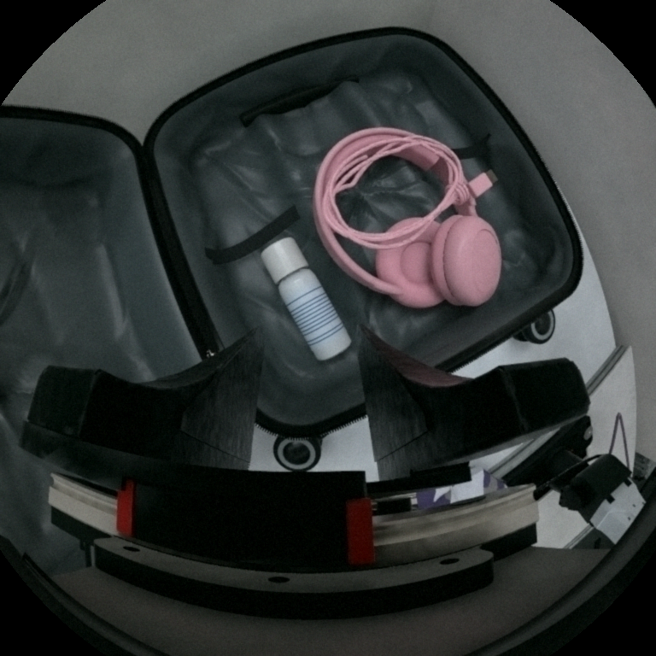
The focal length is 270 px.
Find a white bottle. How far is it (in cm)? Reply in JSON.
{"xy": [307, 291], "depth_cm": 26.2}
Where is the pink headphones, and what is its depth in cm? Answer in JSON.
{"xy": [415, 254], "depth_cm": 25.5}
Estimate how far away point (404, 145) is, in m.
0.227
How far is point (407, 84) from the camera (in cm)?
28.5
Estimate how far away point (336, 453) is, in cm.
33.6
